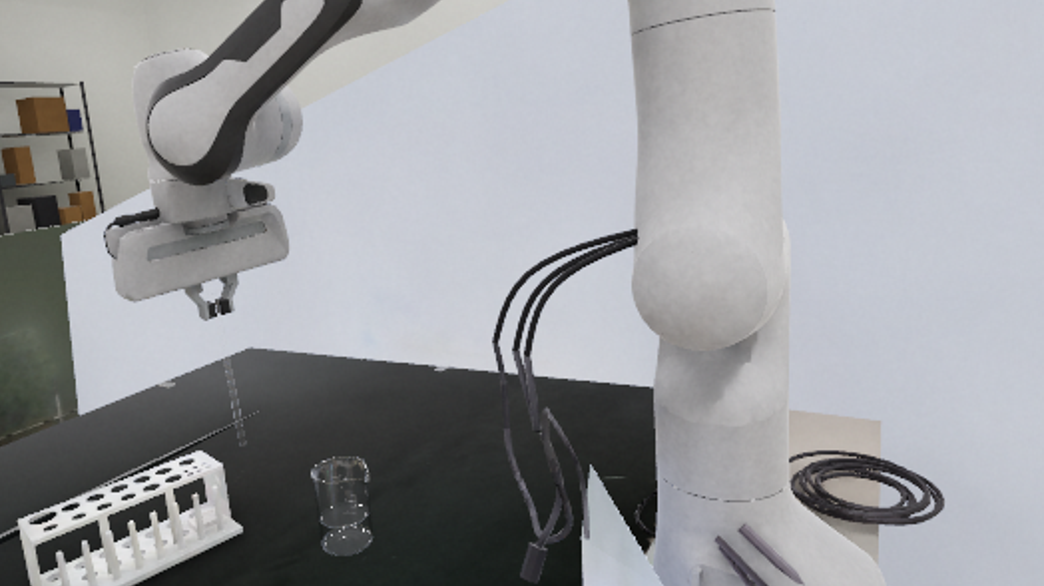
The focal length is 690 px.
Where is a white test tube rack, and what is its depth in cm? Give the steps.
Position in the image: (128, 567)
Opposite edges: (110, 484), (147, 578)
Size in the image = sqrt((147 - 110)^2 + (578 - 484)^2) = 101 px
Real size: about 13.0 cm
Distance from the camera = focal length * real size / size in the image = 690 * 13.0 / 101 = 88.8 cm
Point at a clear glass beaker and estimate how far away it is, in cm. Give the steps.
Position in the image: (337, 521)
Opposite edges: (337, 456), (352, 553)
Size in the image = sqrt((352 - 337)^2 + (553 - 456)^2) = 98 px
Real size: about 11.6 cm
Distance from the camera = focal length * real size / size in the image = 690 * 11.6 / 98 = 81.7 cm
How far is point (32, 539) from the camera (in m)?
0.78
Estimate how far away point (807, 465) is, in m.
0.92
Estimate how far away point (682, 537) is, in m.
0.60
